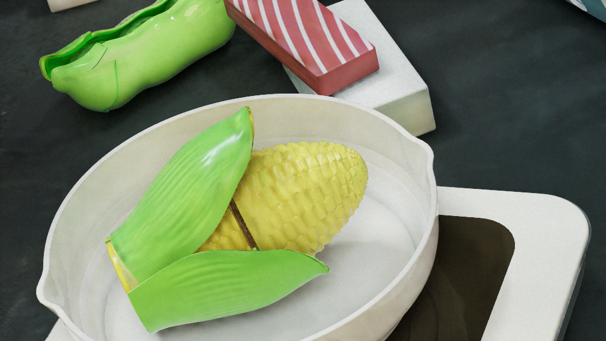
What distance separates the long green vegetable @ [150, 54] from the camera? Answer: around 677 mm
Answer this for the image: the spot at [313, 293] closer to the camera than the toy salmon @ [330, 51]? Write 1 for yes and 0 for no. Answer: 1
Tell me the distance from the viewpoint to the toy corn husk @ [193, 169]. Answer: around 500 mm
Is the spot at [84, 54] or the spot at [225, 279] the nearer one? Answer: the spot at [225, 279]
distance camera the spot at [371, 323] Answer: around 482 mm
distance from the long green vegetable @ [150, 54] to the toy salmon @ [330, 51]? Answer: around 82 mm
